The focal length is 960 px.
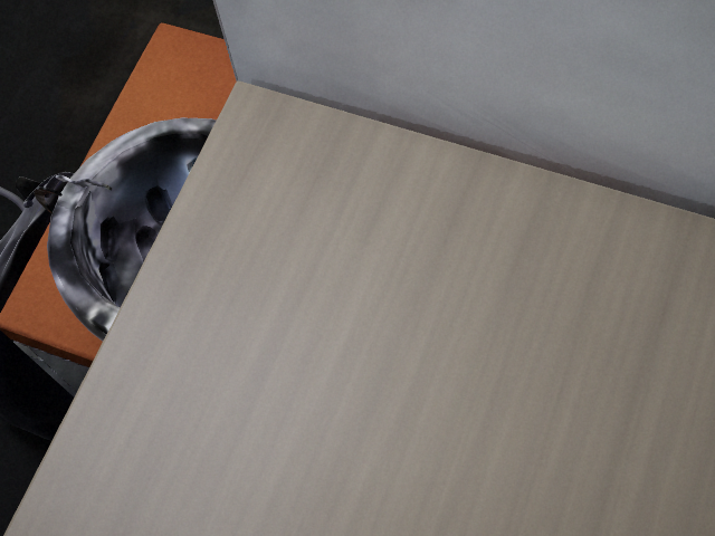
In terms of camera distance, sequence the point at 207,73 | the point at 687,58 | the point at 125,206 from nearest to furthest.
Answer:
the point at 687,58
the point at 125,206
the point at 207,73

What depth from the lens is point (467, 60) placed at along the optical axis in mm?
712

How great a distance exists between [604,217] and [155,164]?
16.60 inches

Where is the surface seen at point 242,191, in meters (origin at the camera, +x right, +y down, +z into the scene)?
(-0.093, -0.062, 0.773)

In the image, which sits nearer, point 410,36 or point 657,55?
point 657,55

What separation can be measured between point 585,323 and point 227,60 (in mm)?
530

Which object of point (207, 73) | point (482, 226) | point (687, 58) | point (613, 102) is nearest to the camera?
point (687, 58)

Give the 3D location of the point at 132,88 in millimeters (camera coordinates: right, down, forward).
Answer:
(-244, -194, 1036)

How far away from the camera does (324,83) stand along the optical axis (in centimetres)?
80.3

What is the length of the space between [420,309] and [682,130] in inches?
9.14

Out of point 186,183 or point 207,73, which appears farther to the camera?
point 207,73

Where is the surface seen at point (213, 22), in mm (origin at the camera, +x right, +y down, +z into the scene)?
(-263, -450, 1755)

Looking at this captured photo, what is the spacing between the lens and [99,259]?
873 mm

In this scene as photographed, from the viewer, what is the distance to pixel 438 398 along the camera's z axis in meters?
0.692

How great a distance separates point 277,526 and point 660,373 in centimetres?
29.4

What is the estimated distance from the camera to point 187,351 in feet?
2.356

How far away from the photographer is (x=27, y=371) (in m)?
1.133

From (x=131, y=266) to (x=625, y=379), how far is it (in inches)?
18.18

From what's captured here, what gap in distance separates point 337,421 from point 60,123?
3.844 ft

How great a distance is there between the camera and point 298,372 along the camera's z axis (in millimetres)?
706

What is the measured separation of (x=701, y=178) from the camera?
742mm

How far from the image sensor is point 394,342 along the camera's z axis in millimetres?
712

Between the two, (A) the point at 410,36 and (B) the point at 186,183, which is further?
(B) the point at 186,183
